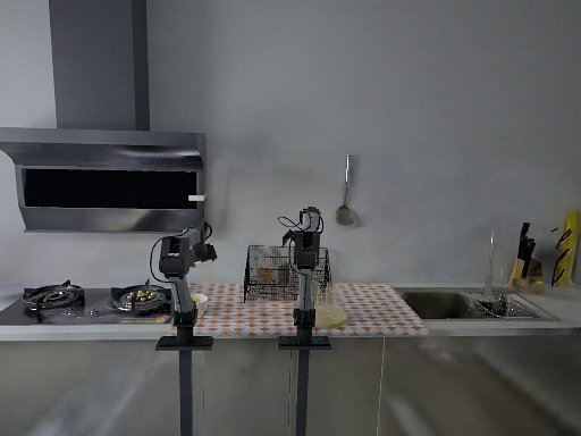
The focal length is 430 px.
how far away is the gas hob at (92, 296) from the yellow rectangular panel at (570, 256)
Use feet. About 8.3ft
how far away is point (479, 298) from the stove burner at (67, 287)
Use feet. About 7.1ft
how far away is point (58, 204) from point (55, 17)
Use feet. About 2.8ft
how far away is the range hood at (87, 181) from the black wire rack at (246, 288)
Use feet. About 3.1ft
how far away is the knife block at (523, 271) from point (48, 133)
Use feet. About 8.0ft
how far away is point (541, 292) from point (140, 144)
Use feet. About 7.2ft
